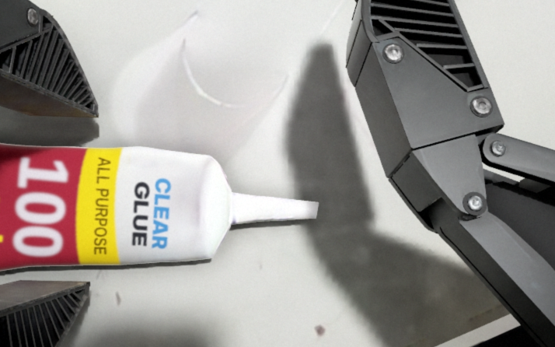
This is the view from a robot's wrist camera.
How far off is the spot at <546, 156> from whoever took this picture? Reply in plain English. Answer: Measured from the camera, the spot at <546, 156> is 118 mm away.
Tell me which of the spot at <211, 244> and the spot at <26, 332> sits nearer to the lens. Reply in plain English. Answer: In the comparison between the spot at <211, 244> and the spot at <26, 332>, the closer to the camera is the spot at <26, 332>.
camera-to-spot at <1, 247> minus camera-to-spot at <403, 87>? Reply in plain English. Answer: The distance from the camera to the spot at <1, 247> minus the distance to the spot at <403, 87> comes out to 63 mm.
